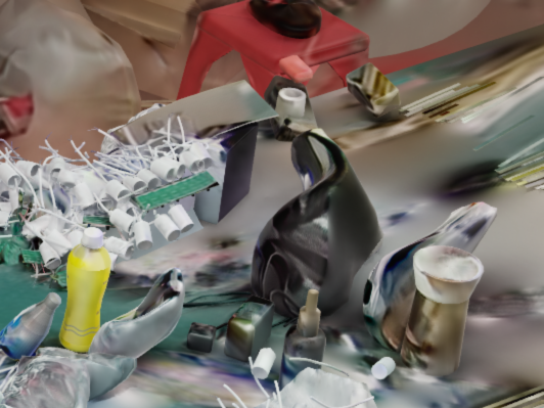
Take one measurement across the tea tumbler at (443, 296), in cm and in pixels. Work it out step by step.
Real size ≈ 20.8 cm
Edges: (433, 376), (450, 246)
Apparent size = √((450 − 433)² + (376 − 246)²) = 131 px
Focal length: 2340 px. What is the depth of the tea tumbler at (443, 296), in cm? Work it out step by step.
Distance from the camera = focal length × real size / apparent size = 2340 × 20.8 / 131 = 371.5 cm
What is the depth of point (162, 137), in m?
4.019
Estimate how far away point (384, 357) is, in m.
3.692
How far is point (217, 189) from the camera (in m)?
4.021
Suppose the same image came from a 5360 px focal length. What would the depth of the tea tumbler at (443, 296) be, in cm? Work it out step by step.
Distance from the camera = focal length × real size / apparent size = 5360 × 20.8 / 131 = 851.1 cm
